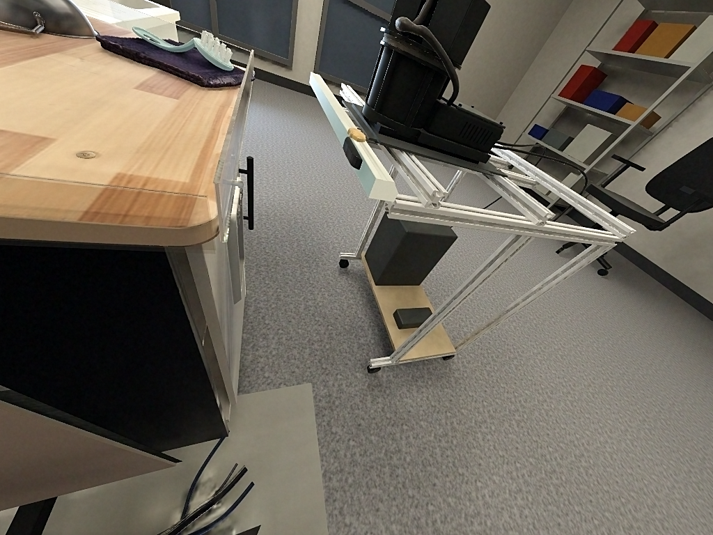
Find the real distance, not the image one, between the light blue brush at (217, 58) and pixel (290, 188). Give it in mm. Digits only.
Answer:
1065
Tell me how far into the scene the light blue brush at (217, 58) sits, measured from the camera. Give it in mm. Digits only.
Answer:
261
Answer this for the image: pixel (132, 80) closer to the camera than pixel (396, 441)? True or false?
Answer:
true
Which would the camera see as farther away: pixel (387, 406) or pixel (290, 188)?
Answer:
pixel (290, 188)
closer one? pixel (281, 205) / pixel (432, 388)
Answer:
pixel (432, 388)
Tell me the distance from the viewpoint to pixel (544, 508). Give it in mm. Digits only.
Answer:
603
